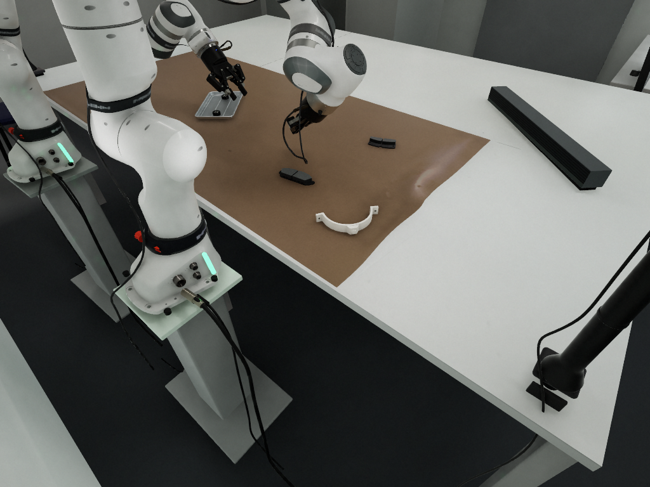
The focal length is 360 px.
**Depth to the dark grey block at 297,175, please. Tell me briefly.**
Approximately 1.02 meters.

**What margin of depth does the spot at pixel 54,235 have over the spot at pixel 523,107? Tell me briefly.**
Around 0.73 meters deeper.

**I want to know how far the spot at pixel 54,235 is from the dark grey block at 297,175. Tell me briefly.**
Roughly 1.69 meters.

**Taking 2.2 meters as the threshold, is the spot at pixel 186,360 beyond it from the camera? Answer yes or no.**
no

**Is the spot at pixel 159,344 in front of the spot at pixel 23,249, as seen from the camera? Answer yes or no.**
yes

